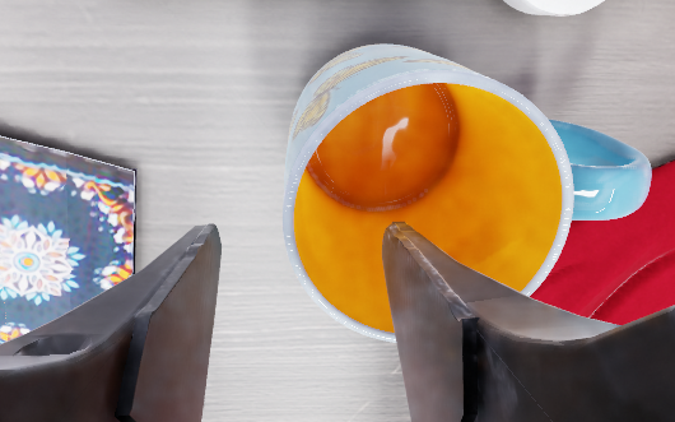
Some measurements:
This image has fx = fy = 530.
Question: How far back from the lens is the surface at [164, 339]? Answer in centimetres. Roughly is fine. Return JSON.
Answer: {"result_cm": 9}

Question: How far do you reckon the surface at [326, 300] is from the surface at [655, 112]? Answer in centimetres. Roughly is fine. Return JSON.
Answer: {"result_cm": 21}

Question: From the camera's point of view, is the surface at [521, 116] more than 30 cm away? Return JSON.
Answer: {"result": false}

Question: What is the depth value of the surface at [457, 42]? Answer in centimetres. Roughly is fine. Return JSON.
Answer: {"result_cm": 25}

